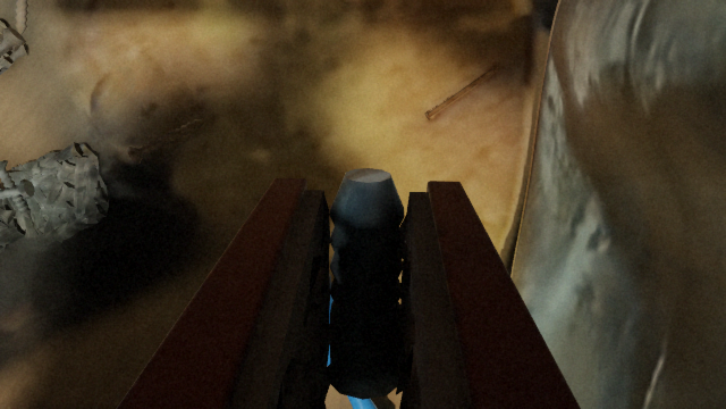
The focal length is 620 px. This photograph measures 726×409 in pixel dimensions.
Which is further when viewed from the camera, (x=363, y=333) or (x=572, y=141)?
(x=572, y=141)

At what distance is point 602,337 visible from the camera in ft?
0.546

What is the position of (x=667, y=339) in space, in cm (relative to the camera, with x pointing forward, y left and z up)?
(14.3, -7.0, -3.1)

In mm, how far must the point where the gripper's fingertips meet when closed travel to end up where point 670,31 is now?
76

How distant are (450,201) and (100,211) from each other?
0.169 m

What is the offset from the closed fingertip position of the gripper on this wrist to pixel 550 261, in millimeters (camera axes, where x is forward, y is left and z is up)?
(118, -56, -9)

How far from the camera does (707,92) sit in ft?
0.306

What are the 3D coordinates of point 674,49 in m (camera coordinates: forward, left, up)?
(0.104, -0.052, 0.026)

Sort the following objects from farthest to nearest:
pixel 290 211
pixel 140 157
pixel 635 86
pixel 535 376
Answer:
pixel 140 157, pixel 635 86, pixel 290 211, pixel 535 376

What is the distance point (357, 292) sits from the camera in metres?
0.063

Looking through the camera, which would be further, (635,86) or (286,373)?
(635,86)

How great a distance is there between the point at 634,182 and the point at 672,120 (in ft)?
0.143

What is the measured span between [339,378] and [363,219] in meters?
0.019

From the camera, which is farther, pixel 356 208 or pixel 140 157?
pixel 140 157

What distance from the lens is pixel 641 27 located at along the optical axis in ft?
0.392

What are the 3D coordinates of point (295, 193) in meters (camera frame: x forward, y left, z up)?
(0.062, 0.007, 0.001)

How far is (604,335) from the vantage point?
166 mm

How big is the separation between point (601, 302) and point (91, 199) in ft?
0.519

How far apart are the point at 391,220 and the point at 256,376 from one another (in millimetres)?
28

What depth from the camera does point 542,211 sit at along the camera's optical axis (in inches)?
7.77

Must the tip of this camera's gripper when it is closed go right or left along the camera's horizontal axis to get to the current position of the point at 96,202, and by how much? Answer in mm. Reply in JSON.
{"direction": "left", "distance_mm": 87}

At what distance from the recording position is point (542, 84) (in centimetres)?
20.0

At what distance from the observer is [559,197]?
188mm

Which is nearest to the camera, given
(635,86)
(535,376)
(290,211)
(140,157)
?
(535,376)

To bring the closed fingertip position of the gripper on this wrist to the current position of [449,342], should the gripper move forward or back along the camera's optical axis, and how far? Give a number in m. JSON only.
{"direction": "back", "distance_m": 0.031}

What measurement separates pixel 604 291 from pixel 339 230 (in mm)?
127

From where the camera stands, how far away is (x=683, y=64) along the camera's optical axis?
0.100 metres
